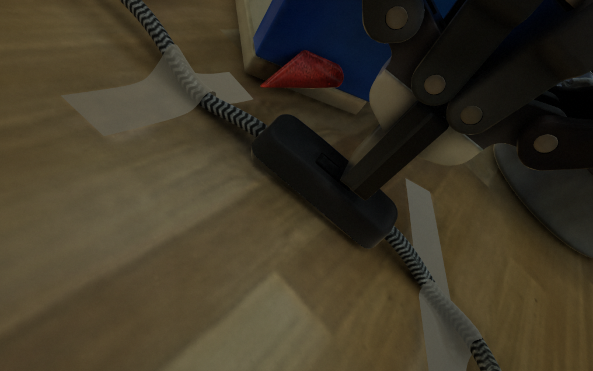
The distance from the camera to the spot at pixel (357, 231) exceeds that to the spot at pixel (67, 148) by 3.1 centimeters.
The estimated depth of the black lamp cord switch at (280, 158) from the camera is 13.3 centimeters.
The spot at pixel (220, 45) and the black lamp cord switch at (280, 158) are 8.5 centimeters apart.
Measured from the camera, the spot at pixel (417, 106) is 10.1 centimeters away.
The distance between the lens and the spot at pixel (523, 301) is 18.6 centimeters.
